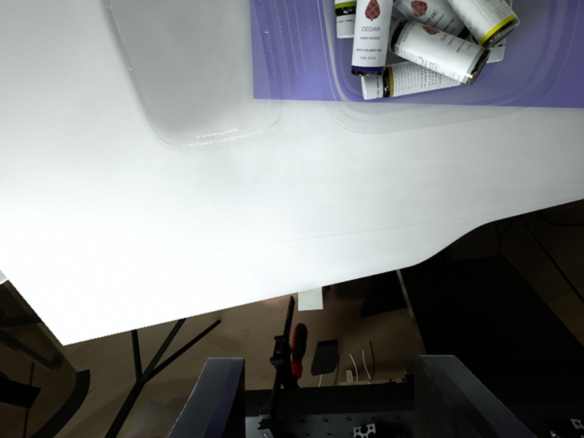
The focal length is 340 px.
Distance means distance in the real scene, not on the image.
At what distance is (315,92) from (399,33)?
7.8 centimetres

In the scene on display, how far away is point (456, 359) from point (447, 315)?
0.613 meters

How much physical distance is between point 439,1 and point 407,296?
0.554 meters

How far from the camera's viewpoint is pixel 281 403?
1.507 feet

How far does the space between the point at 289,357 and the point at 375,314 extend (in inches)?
32.66

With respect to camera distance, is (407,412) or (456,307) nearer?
(407,412)

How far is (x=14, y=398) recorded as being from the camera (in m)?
1.045

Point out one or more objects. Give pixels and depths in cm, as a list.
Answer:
- black stand (113, 430): 74.9 cm
- white bottle (379, 18): 22.5 cm

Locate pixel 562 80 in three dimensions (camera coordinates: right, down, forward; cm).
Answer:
(21.4, -10.9, 27.1)

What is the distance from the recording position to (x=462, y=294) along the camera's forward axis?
71.9 cm

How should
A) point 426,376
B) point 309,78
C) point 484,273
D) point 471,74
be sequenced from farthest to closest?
point 484,273 > point 309,78 > point 471,74 > point 426,376

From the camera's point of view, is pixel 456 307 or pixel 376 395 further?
pixel 456 307

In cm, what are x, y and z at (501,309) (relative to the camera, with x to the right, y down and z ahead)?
(40.5, 17.4, 66.3)

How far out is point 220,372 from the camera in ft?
0.205

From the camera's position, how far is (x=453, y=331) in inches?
22.65

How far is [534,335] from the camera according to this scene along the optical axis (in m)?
0.594

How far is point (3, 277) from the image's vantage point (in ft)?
1.671

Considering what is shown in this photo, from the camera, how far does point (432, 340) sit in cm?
56.9
